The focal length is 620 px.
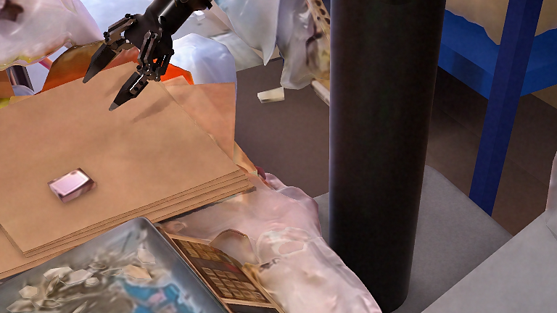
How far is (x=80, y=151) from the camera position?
2.791ft

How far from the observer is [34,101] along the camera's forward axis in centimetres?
95.8

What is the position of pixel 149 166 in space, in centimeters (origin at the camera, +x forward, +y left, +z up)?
(81.9, 17.1, -1.3)

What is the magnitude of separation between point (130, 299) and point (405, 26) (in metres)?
0.395

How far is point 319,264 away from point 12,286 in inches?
13.53

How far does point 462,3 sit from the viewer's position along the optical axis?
4.378 ft

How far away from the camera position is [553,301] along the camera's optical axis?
96mm

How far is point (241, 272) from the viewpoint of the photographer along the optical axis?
0.706 meters

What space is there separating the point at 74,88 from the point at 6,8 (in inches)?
6.77

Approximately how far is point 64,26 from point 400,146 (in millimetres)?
590

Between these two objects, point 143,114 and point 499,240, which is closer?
point 143,114

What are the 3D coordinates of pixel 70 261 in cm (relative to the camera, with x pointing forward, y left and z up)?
(62.5, 21.0, -10.7)

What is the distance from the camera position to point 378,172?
78.0cm

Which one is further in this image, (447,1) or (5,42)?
(447,1)

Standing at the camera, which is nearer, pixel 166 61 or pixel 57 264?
pixel 57 264

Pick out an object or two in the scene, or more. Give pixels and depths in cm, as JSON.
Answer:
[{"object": "scale tray", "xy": [166, 294], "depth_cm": 58.3}, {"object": "small rectangular block", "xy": [68, 185], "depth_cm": 77.8}, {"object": "pale flakes", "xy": [69, 277], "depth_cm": 60.8}, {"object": "loose tan sheet", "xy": [207, 107], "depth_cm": 94.2}]

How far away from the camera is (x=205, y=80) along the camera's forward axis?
59.85 inches

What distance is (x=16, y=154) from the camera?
0.851 m
